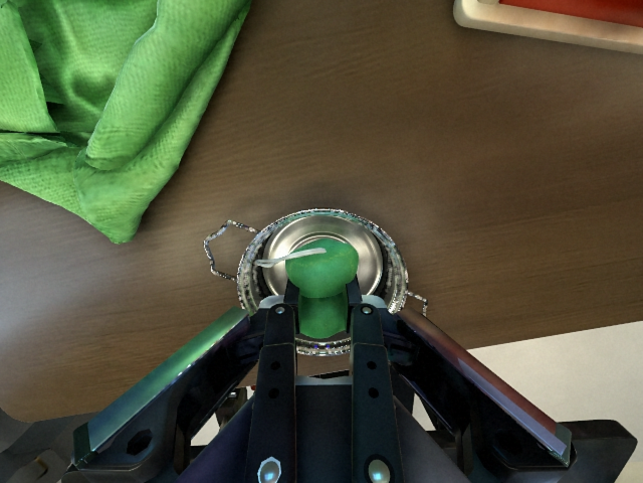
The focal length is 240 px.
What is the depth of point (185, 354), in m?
0.085
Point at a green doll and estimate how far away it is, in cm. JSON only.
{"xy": [316, 274], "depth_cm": 12.1}
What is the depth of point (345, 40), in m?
0.122
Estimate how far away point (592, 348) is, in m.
1.130
